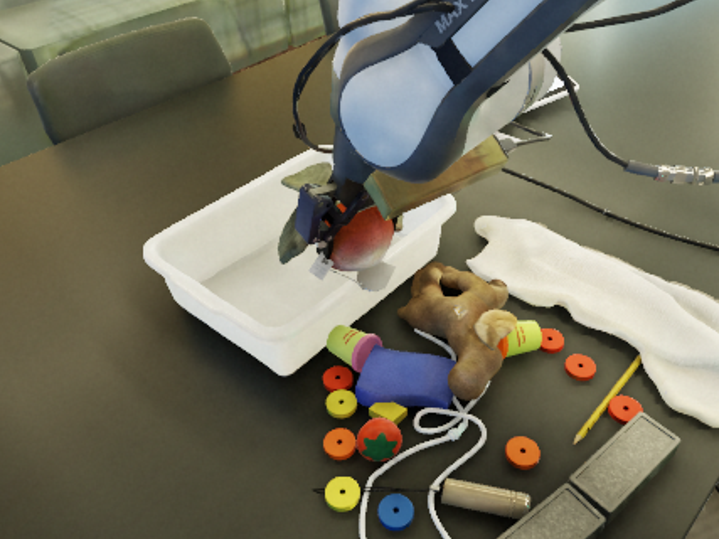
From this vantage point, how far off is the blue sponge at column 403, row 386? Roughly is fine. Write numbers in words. Seventy-three centimetres
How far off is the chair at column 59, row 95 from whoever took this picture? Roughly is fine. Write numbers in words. One hundred twenty-six centimetres
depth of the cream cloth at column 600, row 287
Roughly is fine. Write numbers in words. Eighty-three centimetres
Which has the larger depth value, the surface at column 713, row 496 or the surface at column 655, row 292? The surface at column 713, row 496
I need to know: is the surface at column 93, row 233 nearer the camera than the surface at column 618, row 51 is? Yes
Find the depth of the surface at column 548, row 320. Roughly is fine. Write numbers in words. Eighty-three centimetres
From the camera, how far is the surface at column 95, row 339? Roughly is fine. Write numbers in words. Eighty-five centimetres
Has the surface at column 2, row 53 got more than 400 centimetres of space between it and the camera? No
